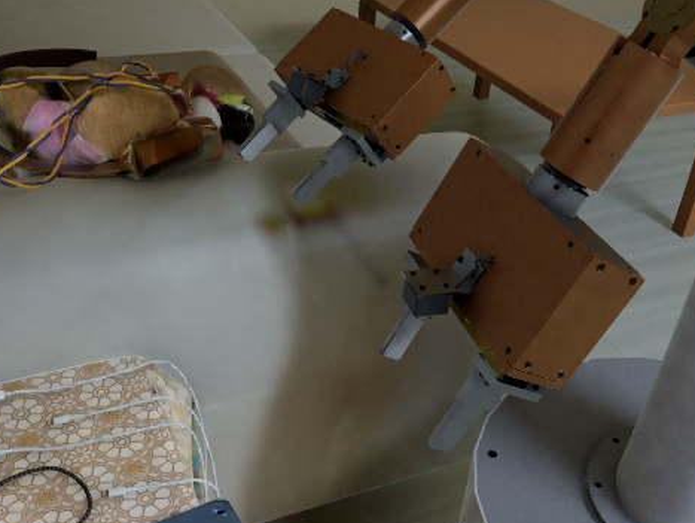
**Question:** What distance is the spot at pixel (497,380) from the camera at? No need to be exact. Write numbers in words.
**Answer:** Forty-six centimetres

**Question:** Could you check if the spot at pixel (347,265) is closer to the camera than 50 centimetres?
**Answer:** No

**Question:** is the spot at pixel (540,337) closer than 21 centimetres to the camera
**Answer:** No

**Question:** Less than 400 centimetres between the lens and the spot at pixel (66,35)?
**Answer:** Yes

